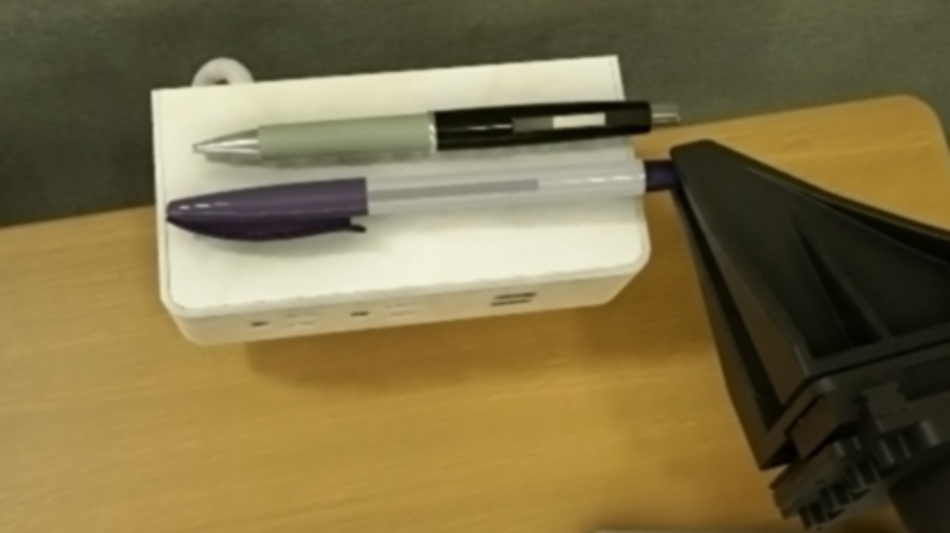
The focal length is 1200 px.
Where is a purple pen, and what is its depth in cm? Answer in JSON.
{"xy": [194, 214], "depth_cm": 32.3}
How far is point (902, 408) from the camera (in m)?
0.266
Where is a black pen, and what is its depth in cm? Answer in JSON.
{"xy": [546, 122], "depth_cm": 34.2}
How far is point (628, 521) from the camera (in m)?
0.401
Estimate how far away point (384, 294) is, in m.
0.337
